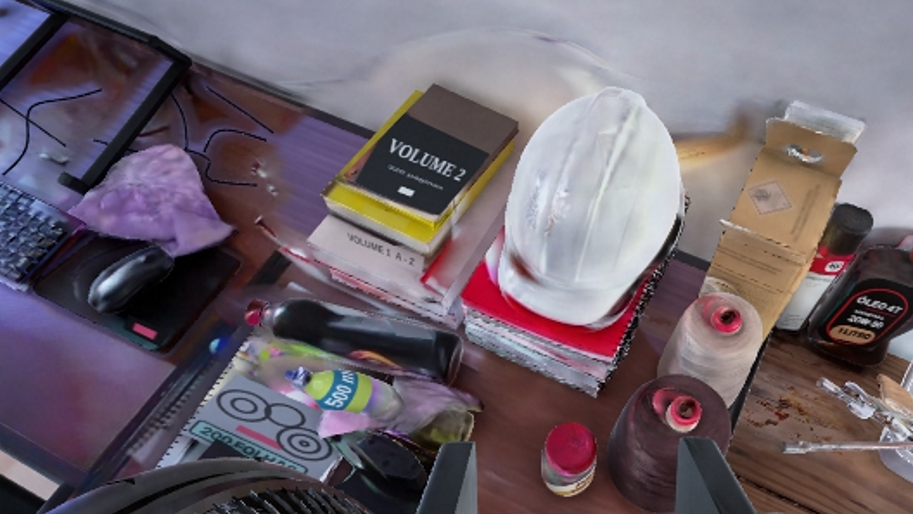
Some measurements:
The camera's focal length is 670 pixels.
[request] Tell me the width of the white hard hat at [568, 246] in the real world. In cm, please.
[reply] 21.2
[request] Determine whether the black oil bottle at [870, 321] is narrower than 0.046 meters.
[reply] No
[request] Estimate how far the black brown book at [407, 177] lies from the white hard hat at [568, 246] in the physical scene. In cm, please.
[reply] 30.8
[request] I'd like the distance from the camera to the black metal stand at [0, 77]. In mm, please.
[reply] 1153
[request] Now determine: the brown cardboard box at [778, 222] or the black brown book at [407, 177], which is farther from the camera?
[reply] black brown book
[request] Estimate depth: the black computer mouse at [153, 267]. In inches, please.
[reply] 37.6
